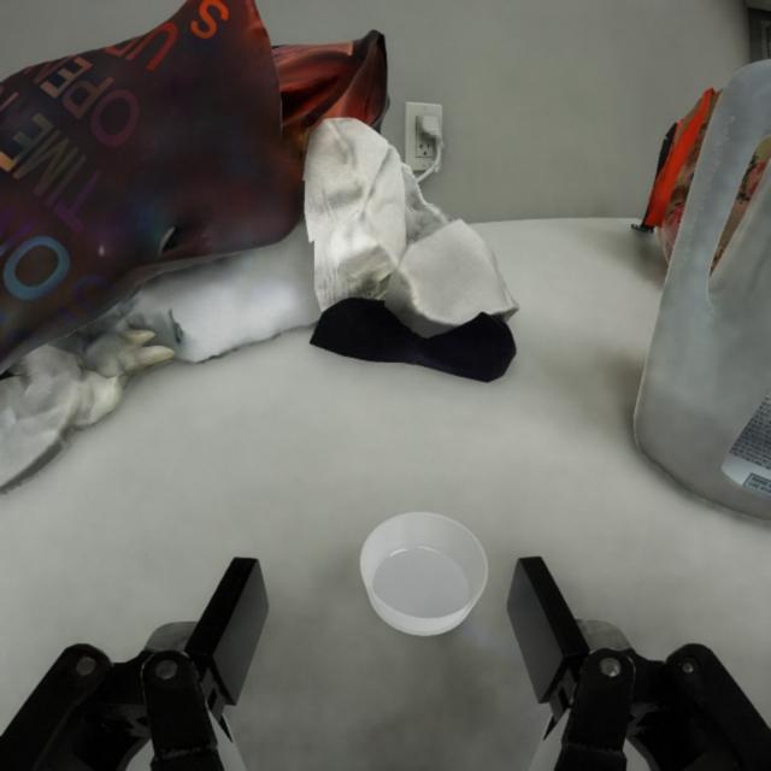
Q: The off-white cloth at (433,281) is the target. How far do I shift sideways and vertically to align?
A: Right by 0.03m, up by 0.09m.
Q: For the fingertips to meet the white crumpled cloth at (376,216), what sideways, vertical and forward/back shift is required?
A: Left by 0.01m, up by 0.13m, forward by 0.16m.
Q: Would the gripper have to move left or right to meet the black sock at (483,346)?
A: Right.
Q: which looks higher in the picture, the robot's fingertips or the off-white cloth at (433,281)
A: The off-white cloth at (433,281).
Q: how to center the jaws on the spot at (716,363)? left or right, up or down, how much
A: Right by 0.16m, up by 0.06m.
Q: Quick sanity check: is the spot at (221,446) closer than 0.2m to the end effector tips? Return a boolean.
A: True
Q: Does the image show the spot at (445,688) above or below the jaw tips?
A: Below.
